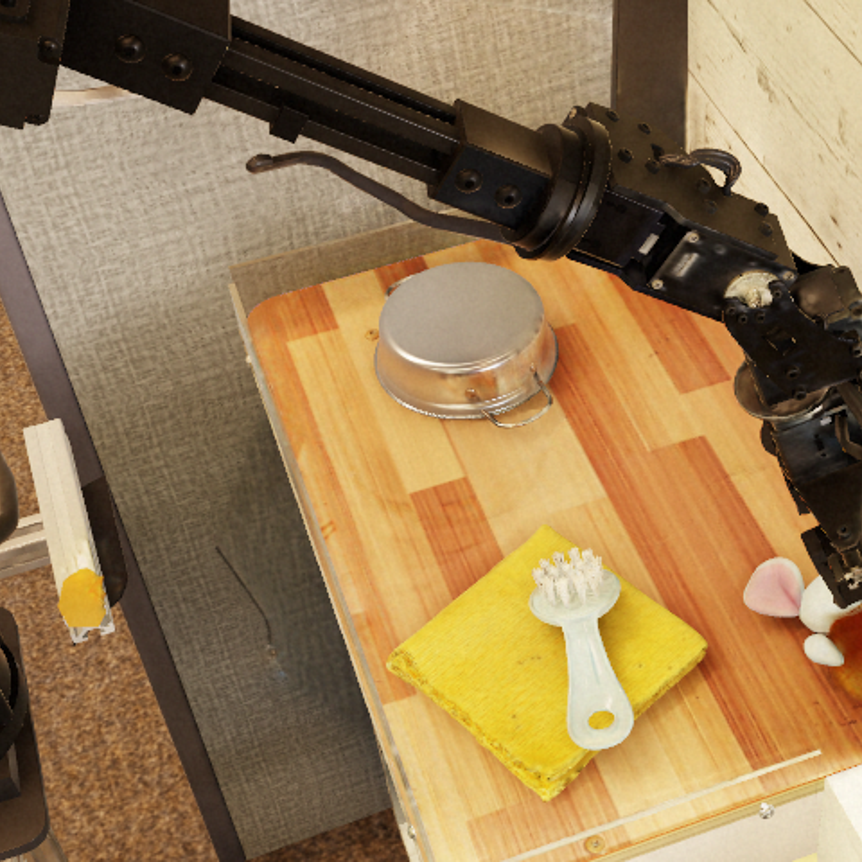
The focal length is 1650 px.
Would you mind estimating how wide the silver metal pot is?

The real width of the silver metal pot is roughly 93 millimeters.

